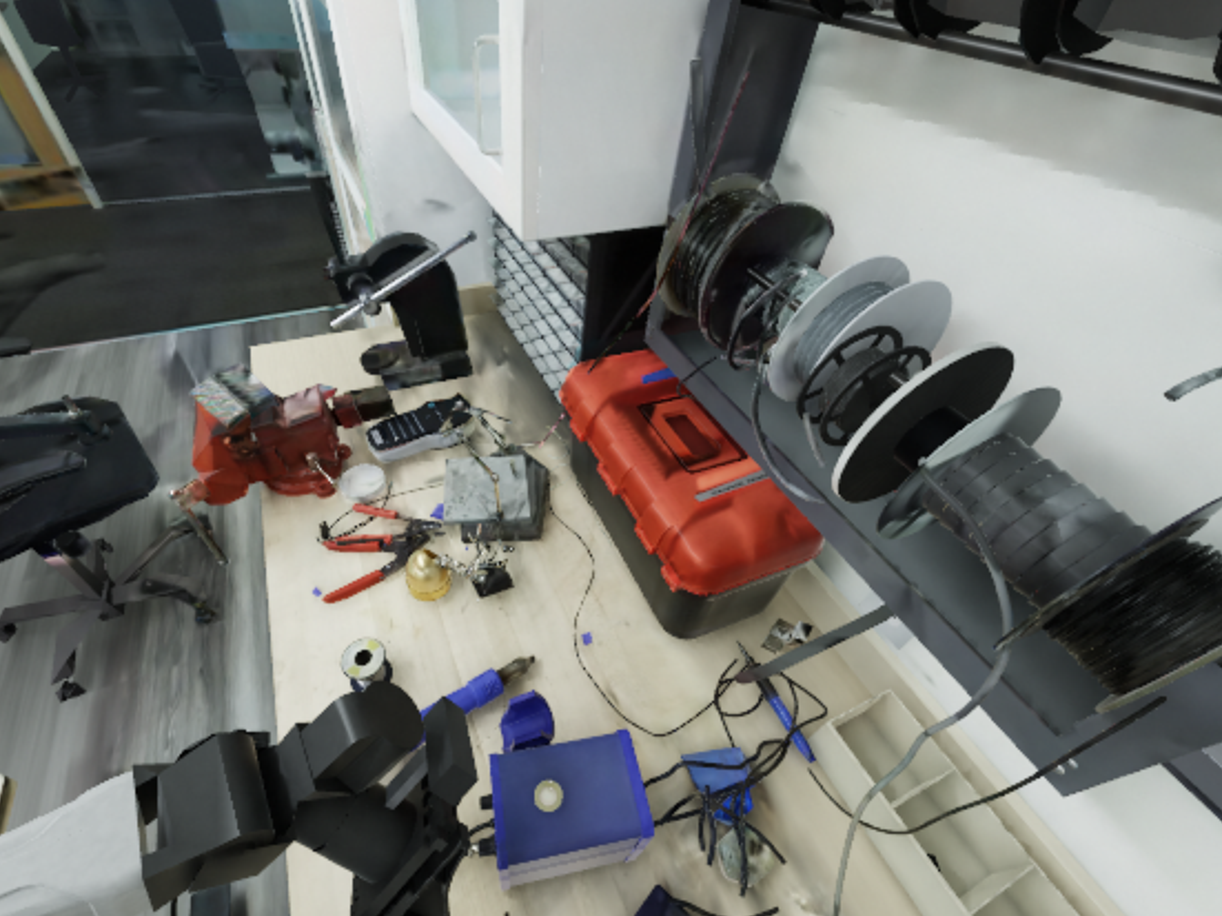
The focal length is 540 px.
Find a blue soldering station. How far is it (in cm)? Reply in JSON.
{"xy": [586, 830], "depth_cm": 50.4}
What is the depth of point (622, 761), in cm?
54.8
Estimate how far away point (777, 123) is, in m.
0.663
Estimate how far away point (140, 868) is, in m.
0.291
